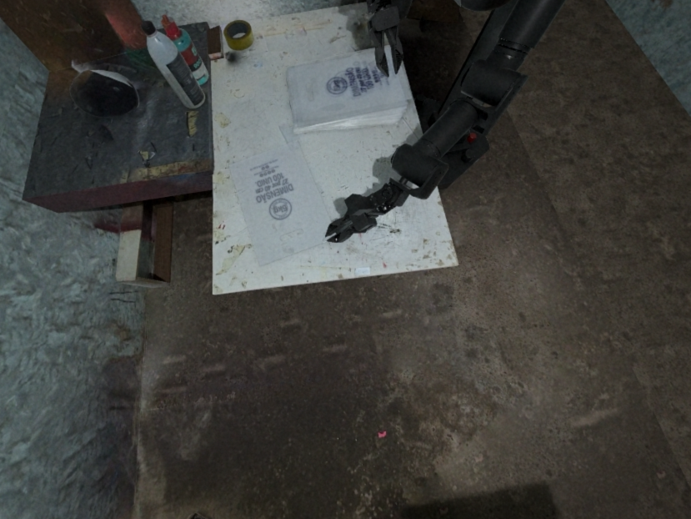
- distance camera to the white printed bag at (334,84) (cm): 94.0
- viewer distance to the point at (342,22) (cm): 105.1
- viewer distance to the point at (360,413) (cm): 147.7
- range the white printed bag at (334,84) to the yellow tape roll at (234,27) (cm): 55.0
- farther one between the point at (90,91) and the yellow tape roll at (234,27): yellow tape roll at (234,27)
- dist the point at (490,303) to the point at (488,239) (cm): 38.1
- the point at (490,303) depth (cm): 164.0
